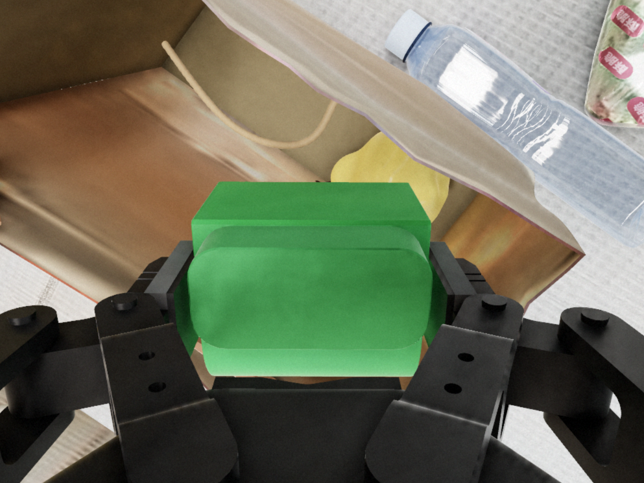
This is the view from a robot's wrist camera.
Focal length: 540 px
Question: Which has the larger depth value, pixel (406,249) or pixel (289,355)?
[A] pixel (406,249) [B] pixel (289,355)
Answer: B

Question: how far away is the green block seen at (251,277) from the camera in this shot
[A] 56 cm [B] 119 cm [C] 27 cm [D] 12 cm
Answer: D

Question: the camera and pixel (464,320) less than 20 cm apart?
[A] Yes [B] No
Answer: A

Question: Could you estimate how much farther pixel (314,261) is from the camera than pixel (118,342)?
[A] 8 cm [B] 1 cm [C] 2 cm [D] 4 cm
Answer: D

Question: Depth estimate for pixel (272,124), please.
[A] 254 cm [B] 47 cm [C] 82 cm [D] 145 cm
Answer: B

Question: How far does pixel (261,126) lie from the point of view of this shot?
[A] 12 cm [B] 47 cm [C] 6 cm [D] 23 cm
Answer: B

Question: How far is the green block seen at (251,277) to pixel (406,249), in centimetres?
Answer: 4 cm

